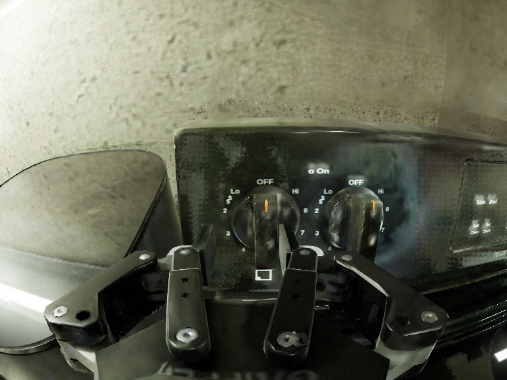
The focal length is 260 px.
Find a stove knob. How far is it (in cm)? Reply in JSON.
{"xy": [262, 238], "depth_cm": 16.5}
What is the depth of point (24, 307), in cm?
9.5
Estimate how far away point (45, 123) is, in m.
0.284
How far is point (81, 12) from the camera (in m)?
0.213
